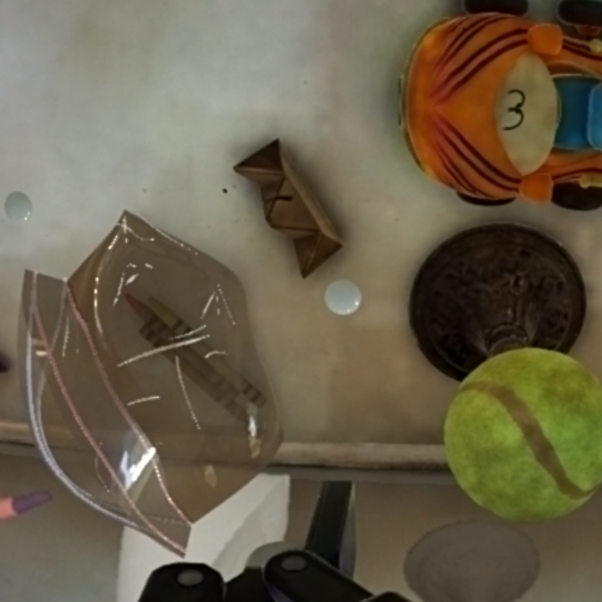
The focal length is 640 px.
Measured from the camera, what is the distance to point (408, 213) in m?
0.314

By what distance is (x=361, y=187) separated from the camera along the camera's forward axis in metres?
0.313

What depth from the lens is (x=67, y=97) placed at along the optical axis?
12.56 inches

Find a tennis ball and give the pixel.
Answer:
[513,418]

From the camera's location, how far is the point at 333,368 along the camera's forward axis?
35.7 centimetres

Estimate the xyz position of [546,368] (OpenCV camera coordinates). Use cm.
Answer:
(8.2, 2.2, 20.3)

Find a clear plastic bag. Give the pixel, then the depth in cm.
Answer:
[199, 416], 30.3 cm

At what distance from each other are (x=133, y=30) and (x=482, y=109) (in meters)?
0.180

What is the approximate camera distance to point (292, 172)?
0.996 feet

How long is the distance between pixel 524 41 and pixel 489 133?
3.9cm

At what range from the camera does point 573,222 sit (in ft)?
0.982

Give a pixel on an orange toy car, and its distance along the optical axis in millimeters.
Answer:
[493,74], 225 millimeters

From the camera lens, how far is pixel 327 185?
0.315m

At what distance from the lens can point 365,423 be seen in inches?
14.50

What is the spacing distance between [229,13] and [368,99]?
0.080 m

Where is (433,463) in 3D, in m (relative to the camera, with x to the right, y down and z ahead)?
(0.075, 0.094, 0.357)
